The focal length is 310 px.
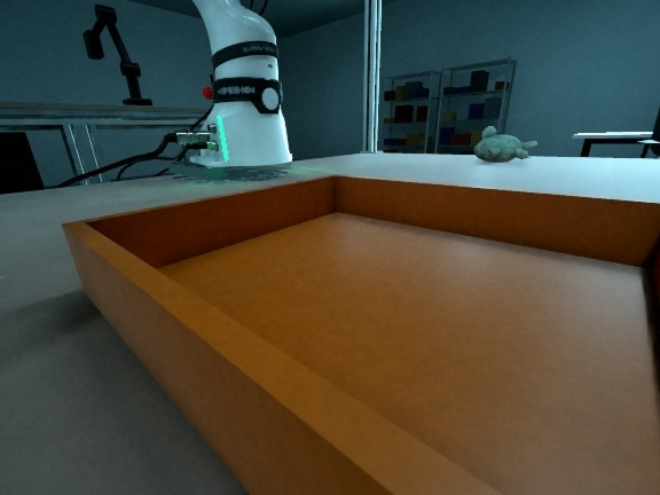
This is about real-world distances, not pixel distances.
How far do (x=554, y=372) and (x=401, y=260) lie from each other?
96 mm

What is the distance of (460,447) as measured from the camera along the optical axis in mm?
76

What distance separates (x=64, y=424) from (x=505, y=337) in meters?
0.147

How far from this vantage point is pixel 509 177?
0.515 meters

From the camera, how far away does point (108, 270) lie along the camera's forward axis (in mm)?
104

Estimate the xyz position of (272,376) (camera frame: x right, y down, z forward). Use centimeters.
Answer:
(-1.0, 2.2, 5.2)

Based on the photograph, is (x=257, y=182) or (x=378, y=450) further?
(x=257, y=182)

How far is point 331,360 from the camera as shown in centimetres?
10.6

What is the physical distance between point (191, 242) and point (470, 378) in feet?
0.558

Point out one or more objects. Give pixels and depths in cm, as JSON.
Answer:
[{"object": "green plush toy", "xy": [489, 151], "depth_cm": 68.8}]

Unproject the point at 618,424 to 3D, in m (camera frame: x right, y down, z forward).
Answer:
(0.075, 0.046, 0.082)

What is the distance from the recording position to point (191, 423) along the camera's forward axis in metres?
0.087

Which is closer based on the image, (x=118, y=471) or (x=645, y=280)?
(x=118, y=471)

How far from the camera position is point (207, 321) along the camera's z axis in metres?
0.067

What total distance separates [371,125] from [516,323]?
1.090m

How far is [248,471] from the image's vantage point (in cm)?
6.6

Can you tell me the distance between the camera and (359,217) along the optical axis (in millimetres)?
281
